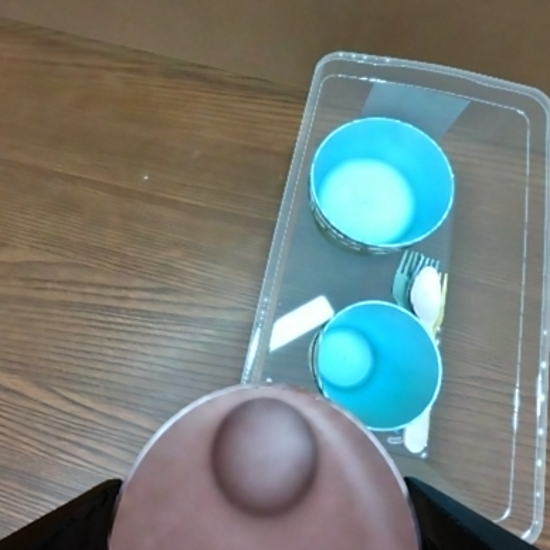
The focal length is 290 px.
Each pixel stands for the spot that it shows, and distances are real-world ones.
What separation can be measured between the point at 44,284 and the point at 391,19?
0.40 meters

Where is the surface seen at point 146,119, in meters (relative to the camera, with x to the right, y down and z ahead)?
(-0.149, -0.177, 0.335)

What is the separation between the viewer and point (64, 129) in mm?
328

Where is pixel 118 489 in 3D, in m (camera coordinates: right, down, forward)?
(-0.040, 0.055, 0.072)

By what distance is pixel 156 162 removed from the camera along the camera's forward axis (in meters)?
0.32

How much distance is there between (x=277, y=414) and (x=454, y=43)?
13.29 inches

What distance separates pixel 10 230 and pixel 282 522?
1.192ft

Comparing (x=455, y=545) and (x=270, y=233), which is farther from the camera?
(x=270, y=233)

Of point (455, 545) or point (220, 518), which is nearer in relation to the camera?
point (455, 545)

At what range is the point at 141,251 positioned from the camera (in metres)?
0.30

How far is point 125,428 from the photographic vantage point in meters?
0.26

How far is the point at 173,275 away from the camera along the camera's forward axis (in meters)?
0.29

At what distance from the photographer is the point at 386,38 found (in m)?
0.28

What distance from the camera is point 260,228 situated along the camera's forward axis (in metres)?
0.31

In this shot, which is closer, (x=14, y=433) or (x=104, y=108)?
(x=14, y=433)

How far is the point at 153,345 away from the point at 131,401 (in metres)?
0.05

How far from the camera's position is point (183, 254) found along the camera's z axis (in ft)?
0.98
